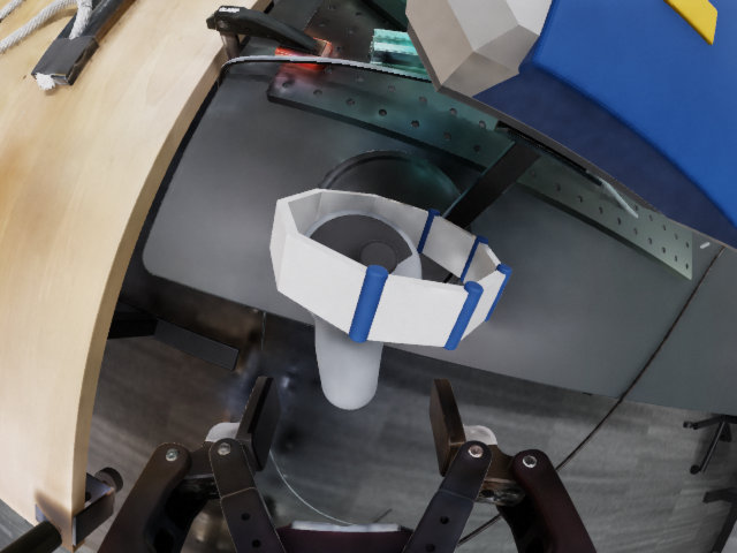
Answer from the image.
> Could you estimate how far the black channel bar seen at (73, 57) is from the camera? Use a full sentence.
The depth at the black channel bar seen at (73, 57) is 209mm.
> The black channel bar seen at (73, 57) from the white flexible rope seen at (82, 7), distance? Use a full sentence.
From the black channel bar seen at (73, 57) to the white flexible rope seen at (82, 7) it is 67mm.
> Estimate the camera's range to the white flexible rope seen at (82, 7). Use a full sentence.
The camera is separated from the white flexible rope seen at (82, 7) by 201mm.
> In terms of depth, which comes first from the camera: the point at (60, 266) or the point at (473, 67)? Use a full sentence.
Weighing the point at (60, 266) against the point at (473, 67) for camera distance, the nearer is the point at (473, 67).
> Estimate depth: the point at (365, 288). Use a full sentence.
The point at (365, 288) appears at a camera distance of 91mm.
